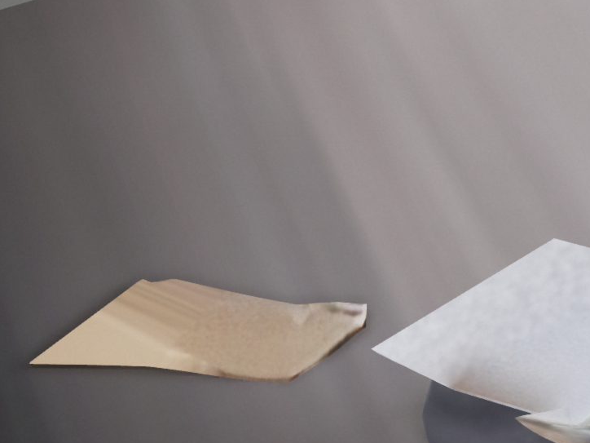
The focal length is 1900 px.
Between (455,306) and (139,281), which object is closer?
(455,306)

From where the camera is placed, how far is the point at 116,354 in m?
1.18

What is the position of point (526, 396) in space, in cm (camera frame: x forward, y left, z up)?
(98.3, -12.0, -9.0)

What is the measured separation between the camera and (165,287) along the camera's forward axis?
1212 millimetres

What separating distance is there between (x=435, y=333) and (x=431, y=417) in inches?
4.77

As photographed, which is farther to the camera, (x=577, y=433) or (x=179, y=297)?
(x=179, y=297)

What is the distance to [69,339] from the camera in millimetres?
1190

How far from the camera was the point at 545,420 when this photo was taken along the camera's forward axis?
0.96m

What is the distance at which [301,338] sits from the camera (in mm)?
1190

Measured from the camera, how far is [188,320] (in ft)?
3.93

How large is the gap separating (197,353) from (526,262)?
264mm

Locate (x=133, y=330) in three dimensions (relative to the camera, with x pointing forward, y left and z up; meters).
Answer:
(1.194, 0.102, -0.069)

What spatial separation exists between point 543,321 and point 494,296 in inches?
1.21

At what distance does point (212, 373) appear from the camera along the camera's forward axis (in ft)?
3.87

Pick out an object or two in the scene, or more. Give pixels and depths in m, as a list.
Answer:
- cardboard sheet [208, 326]: 1.195 m
- white slab [577, 327]: 0.983 m

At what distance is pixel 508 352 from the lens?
994 millimetres

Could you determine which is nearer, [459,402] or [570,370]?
[570,370]

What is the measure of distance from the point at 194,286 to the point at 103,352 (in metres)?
0.07
